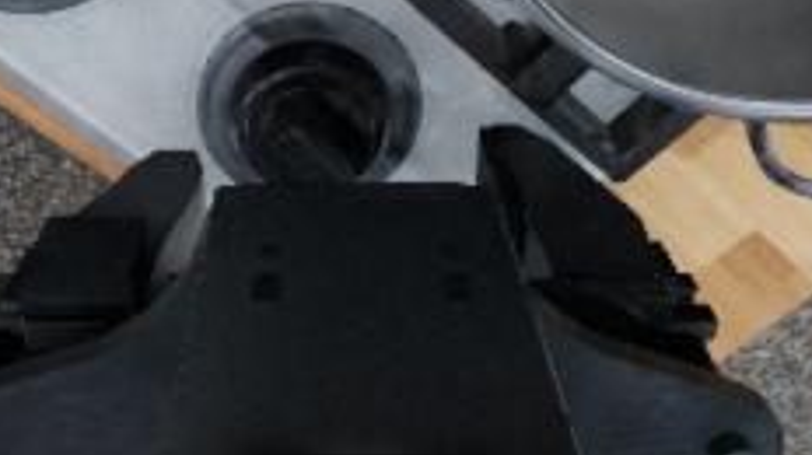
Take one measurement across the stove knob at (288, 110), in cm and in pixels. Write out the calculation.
True span ≈ 3.4 cm
Opposite edges: (227, 110), (392, 110)
Span in the image = 392 - 227 = 165 px
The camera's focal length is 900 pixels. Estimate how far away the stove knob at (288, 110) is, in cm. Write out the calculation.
Distance from the camera = focal length * true span / span in the image = 900 * 3.4 / 165 = 18.5 cm
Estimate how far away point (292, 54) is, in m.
0.184
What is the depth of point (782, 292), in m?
0.236
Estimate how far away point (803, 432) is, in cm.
99.2
